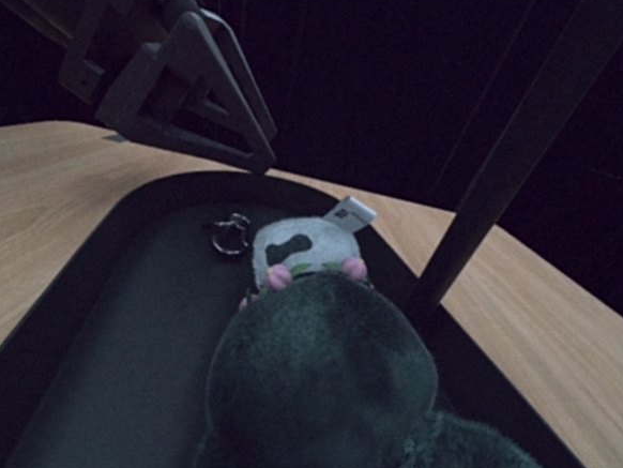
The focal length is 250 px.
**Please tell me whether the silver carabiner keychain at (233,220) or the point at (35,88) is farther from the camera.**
point at (35,88)

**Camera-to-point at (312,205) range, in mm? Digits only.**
220

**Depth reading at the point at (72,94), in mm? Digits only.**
1293

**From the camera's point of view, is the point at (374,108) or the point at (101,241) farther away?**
point at (374,108)

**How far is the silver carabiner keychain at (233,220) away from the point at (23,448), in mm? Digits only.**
138

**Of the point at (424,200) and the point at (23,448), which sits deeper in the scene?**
point at (424,200)

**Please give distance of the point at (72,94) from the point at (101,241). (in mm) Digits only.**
1803

